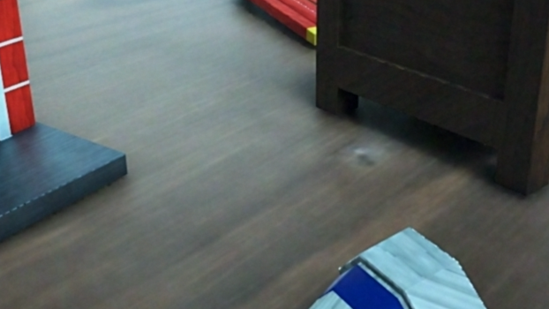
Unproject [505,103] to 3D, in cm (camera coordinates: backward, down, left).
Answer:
(-25.1, -1.5, -7.0)

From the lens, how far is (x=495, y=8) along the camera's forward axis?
24.5 centimetres

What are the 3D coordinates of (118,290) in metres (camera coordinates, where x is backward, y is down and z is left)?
(-0.215, 0.036, 0.041)

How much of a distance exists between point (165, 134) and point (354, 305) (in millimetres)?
158

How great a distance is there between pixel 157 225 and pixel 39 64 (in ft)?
0.531

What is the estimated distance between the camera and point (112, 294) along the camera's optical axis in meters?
0.213

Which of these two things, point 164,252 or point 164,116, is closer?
point 164,252

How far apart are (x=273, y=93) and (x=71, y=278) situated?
14.2 centimetres

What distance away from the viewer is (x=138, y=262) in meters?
0.226

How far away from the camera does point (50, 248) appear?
23.3cm

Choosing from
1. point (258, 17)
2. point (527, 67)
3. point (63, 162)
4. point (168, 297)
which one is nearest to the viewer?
point (168, 297)

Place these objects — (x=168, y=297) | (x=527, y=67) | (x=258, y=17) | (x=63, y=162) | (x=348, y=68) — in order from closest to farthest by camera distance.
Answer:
(x=168, y=297)
(x=527, y=67)
(x=63, y=162)
(x=348, y=68)
(x=258, y=17)

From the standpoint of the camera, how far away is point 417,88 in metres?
0.276

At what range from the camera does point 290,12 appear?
1.333 ft

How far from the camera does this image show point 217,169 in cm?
27.6

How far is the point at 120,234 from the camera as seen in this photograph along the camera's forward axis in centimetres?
24.0

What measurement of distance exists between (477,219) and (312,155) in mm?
64

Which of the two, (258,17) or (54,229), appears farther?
(258,17)

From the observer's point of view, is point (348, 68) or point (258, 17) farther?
point (258, 17)

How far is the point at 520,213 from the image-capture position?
24.8 cm

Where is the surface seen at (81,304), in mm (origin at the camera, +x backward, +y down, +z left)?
(-209, 38, 49)

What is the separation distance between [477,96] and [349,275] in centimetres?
11.3

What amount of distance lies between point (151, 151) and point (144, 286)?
0.270 ft
